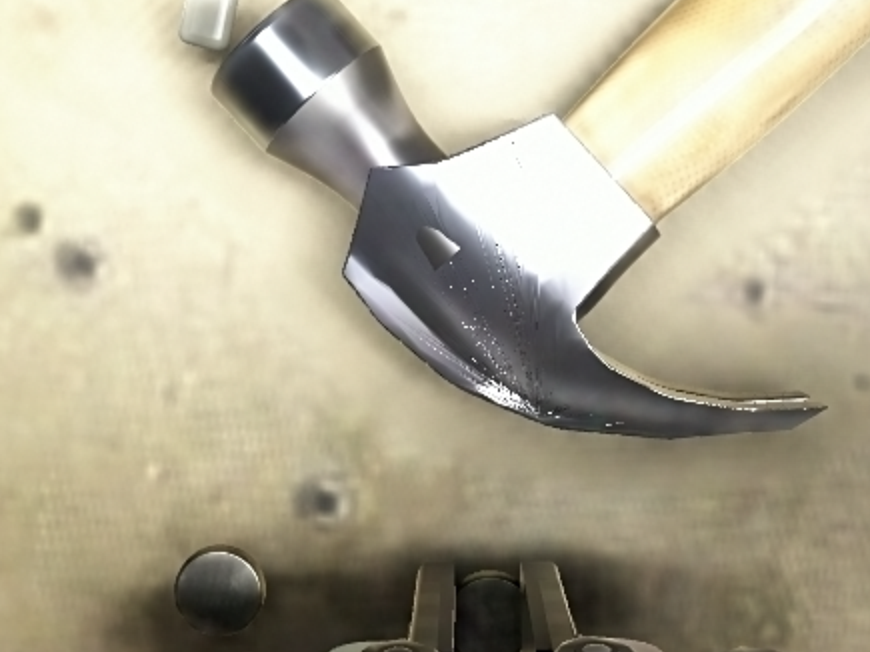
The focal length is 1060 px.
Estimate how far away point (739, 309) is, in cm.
18.2
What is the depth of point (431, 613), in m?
0.158
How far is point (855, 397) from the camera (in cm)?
18.3
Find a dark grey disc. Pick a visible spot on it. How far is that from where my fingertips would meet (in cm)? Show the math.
Where the fingertips would meet: pixel (490, 619), depth ≈ 18.3 cm
Dark grey disc: pixel (229, 591), depth ≈ 18.1 cm
Forward = object depth - fingertip depth = 18.1 - 18.3 = -0.2 cm
Right of the fingertips ≈ -4.5 cm
Down from the fingertips ≈ -0.6 cm
Total distance = sqrt(forward^2 + right^2 + down^2) = sqrt((-0.2)^2 + (-4.5)^2 + (-0.6)^2) = 4.5 cm
